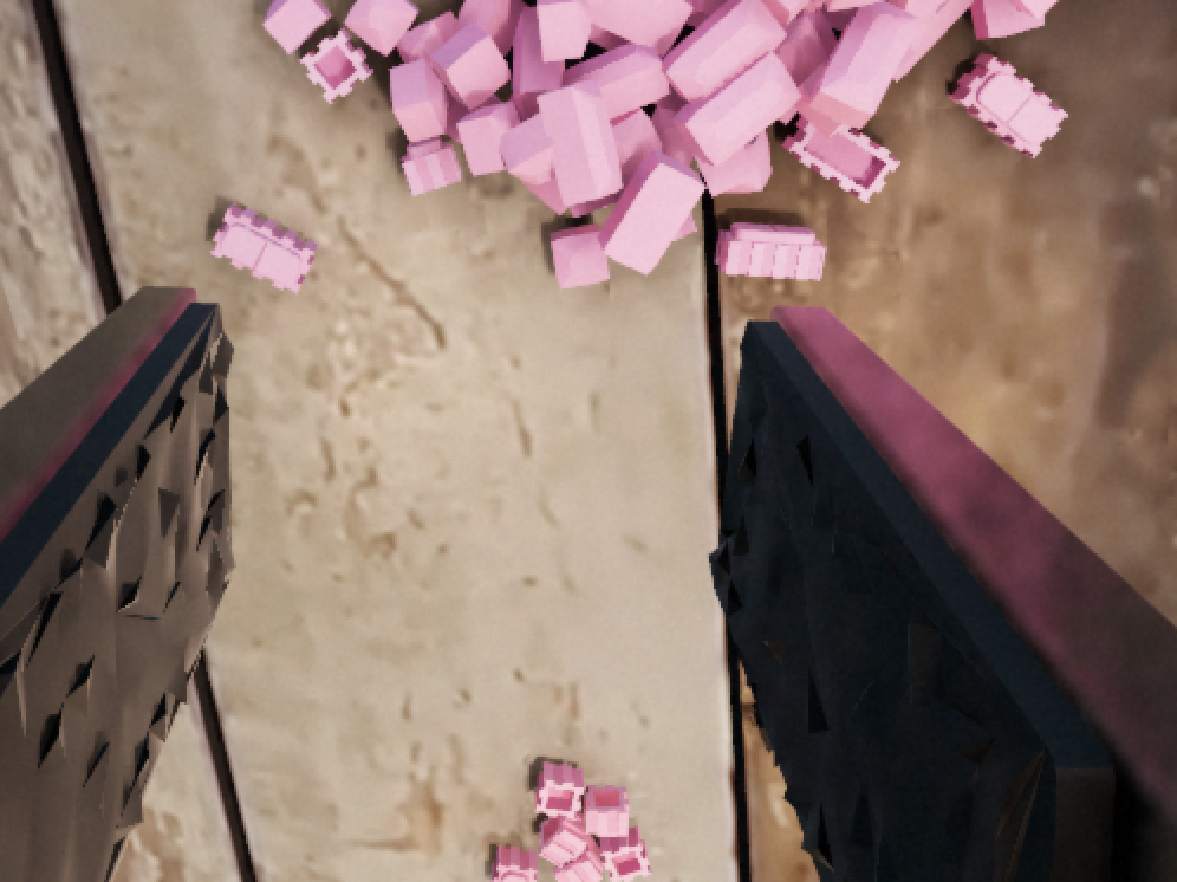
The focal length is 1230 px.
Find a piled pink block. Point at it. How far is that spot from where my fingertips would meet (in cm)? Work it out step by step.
Where the fingertips would meet: at (478, 450), depth ~ 9.2 cm
Piled pink block: at (856, 100), depth ~ 16.1 cm
Ahead = object depth - fingertip depth = 16.1 - 9.2 = 6.9 cm
Right of the fingertips ~ 5.1 cm
Down from the fingertips ~ -4.3 cm
Total distance = sqrt(ahead**2 + right**2 + down**2) = sqrt(6.9**2 + 5.1**2 + (-4.3)**2) = 9.6 cm
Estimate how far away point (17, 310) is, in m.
0.202
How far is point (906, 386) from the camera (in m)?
0.073
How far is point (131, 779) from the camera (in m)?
0.067
